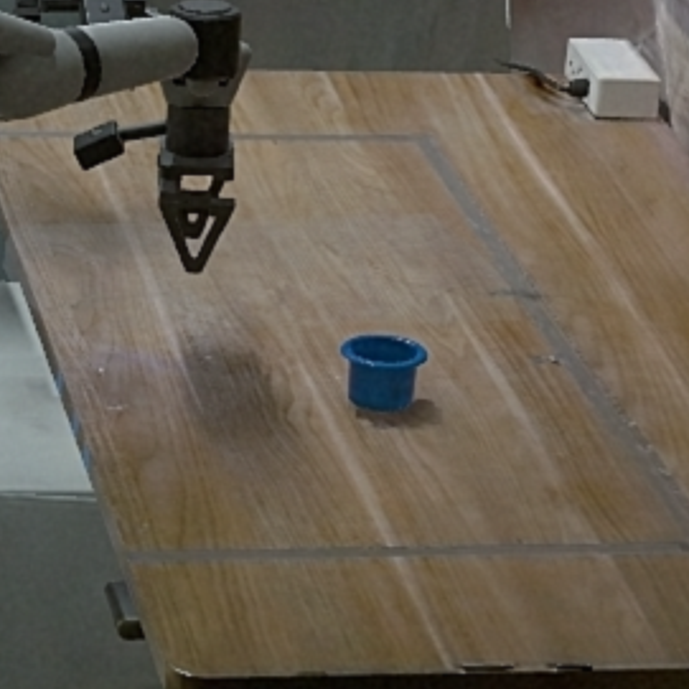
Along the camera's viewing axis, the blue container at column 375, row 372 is 4.15 m out.
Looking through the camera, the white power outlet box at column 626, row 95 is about 4.97 m away.
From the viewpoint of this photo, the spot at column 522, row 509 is 3.98 m away.
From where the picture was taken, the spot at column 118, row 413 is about 4.12 m away.
